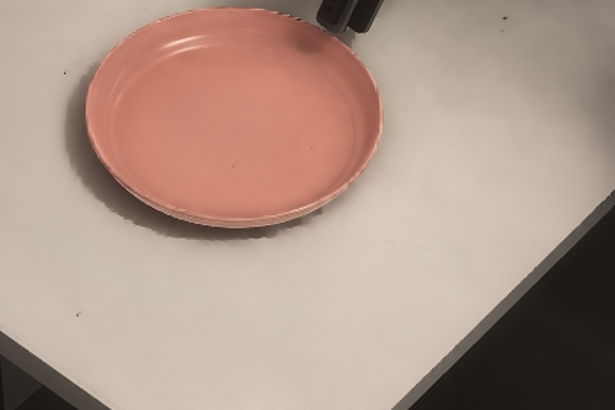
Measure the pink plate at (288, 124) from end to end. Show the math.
True size ≈ 20.1 cm
Opposite edges: (84, 117), (383, 117)
Size in the image = 383 − 84 = 299 px
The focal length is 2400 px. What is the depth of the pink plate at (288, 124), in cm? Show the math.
Depth = focal length × true size / size in the image = 2400 × 20.1 / 299 = 161.3 cm
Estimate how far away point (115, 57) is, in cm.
164.6
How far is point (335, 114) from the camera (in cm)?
164.0
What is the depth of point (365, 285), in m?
1.544
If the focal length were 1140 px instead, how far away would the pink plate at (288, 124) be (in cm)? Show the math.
Depth = focal length × true size / size in the image = 1140 × 20.1 / 299 = 76.6 cm
